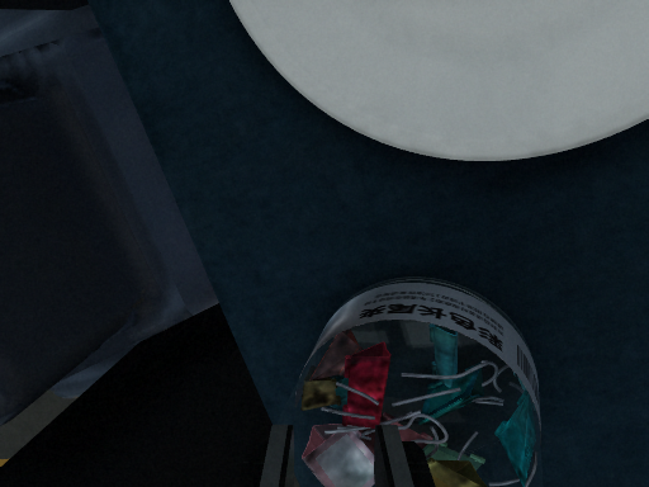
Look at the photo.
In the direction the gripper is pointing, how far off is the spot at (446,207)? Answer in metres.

0.074

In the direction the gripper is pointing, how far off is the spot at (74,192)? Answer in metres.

0.268

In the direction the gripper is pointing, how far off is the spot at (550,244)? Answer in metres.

0.064

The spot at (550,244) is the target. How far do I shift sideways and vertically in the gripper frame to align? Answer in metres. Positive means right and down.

[0.087, -0.054]

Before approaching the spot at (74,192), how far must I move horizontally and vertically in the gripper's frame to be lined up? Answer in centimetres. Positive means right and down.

[-19.3, -4.4]

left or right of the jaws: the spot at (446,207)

right

